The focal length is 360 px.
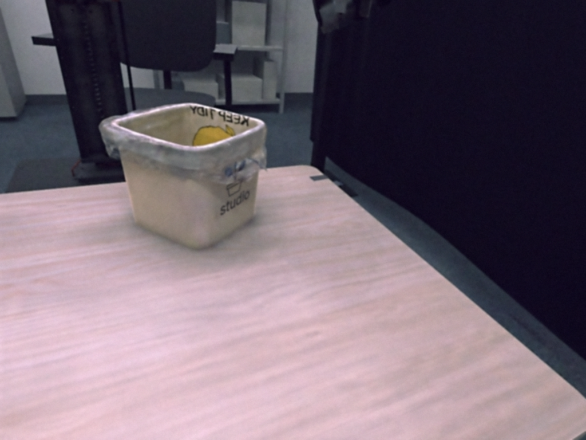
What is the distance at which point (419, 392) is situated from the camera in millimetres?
334

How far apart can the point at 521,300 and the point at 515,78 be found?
65.1 cm

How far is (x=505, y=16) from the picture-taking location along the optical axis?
103.8 centimetres

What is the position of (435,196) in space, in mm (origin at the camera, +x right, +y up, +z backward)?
(553, 92, -1404)

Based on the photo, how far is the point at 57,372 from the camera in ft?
1.048

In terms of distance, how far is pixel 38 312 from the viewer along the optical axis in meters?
0.374

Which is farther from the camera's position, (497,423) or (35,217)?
(35,217)

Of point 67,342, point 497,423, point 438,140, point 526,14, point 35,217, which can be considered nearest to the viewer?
point 497,423

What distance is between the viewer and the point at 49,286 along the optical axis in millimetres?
407

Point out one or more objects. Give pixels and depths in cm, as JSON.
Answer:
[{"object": "container", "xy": [134, 142], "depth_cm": 42.1}]

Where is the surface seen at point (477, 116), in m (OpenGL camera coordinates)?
(0.601, 0.336, -1.175)

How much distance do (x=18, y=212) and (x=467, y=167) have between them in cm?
124.2

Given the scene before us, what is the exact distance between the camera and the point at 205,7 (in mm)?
1478

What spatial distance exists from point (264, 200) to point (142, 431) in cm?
40.1

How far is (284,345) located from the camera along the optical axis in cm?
36.5

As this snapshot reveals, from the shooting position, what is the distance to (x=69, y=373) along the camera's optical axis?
31.9cm

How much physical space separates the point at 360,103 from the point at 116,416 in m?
1.594

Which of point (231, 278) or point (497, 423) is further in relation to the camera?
point (231, 278)
